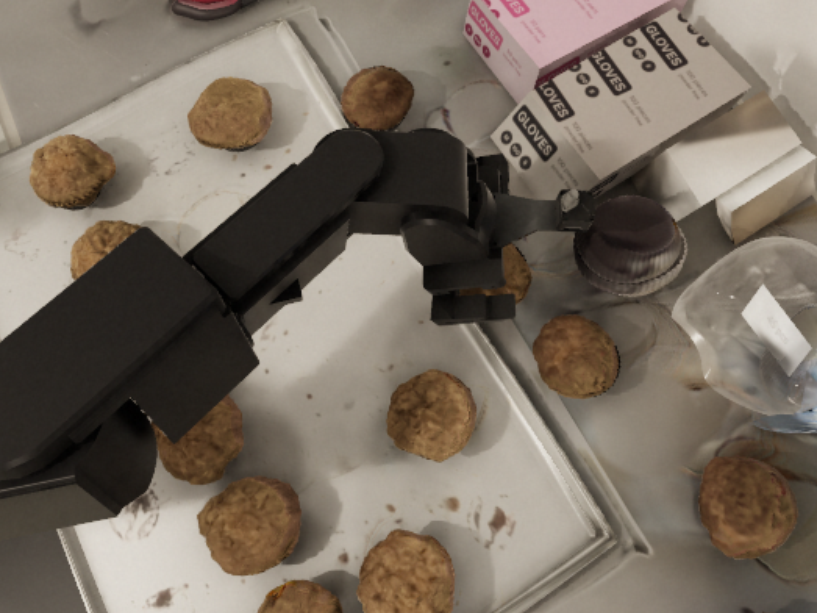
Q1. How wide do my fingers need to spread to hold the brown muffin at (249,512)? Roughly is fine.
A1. 8 centimetres.

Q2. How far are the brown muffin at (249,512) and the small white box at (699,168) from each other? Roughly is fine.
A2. 49 centimetres.

